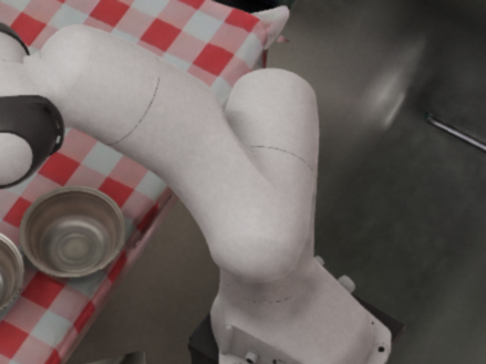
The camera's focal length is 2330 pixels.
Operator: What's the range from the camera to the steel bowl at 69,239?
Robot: 2.94 m
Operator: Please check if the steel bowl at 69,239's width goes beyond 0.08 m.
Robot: yes
